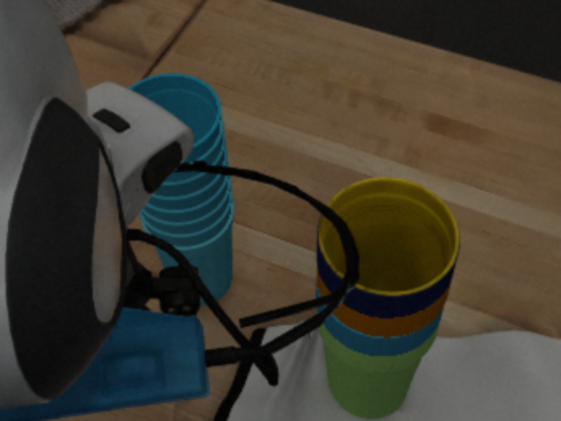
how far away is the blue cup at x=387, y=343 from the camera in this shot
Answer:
~526 millimetres.
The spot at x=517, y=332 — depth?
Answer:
~695 millimetres.
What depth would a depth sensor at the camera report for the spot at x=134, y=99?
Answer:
~441 millimetres.
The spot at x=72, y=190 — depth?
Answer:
~277 millimetres.
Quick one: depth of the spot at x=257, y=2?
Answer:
~970 millimetres.
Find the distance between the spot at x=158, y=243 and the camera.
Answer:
~433 millimetres.
